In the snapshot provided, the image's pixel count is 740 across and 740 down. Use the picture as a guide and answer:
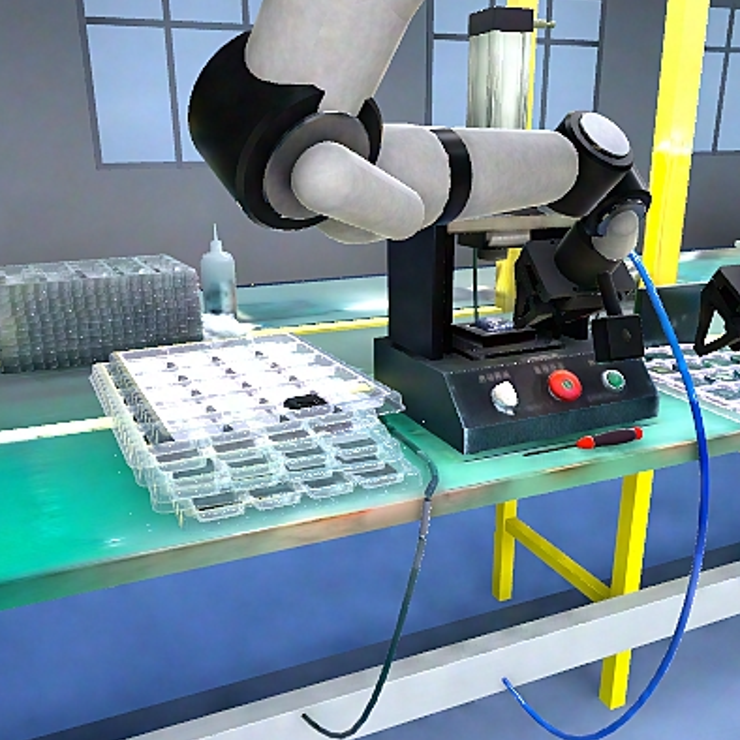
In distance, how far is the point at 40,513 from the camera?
68.7 cm

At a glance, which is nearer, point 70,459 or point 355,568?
point 70,459

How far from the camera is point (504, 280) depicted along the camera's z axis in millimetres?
1568

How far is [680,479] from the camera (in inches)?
96.84

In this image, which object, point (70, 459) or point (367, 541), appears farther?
point (367, 541)

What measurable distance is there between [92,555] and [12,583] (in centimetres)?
6.5

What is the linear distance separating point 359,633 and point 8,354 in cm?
99.9

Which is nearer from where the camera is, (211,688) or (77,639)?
(211,688)

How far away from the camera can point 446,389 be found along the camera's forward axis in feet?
2.669

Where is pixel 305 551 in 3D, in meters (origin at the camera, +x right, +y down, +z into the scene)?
(-0.182, 0.510, 2.027)

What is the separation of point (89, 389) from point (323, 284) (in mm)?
888

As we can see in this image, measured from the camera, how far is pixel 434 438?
0.864 m

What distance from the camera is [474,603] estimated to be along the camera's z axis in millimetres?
1786

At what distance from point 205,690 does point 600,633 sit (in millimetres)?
805

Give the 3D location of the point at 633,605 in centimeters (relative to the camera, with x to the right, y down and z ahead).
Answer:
(48.2, 43.1, 132.7)

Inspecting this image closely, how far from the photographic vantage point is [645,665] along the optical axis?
1568 mm

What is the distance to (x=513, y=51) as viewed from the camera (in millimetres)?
846
